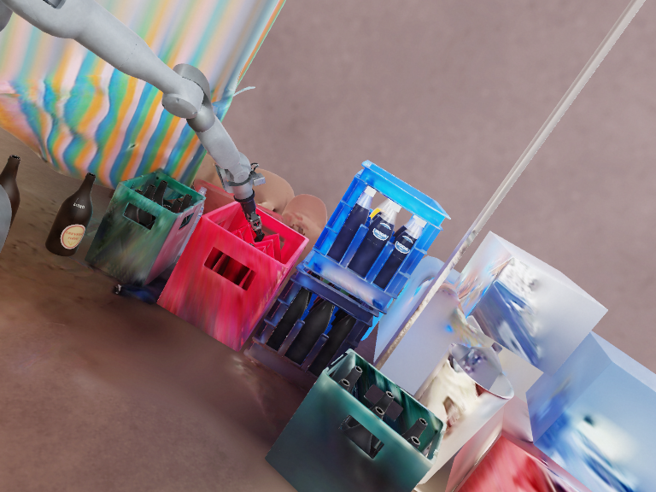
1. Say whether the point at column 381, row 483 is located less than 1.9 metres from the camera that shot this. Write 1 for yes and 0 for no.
1
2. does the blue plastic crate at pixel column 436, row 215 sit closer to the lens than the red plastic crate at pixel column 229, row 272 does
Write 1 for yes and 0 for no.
1
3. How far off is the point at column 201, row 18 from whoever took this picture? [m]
I'd say 1.35 metres.
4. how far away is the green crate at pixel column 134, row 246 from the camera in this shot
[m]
I'd estimate 1.41 metres.
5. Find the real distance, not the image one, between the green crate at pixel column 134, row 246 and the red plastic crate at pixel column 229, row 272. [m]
Roughly 0.31 metres in a straight line.
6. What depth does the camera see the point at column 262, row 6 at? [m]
1.37 metres, roughly.
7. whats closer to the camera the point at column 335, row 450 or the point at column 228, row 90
The point at column 335, row 450, by the look of it.
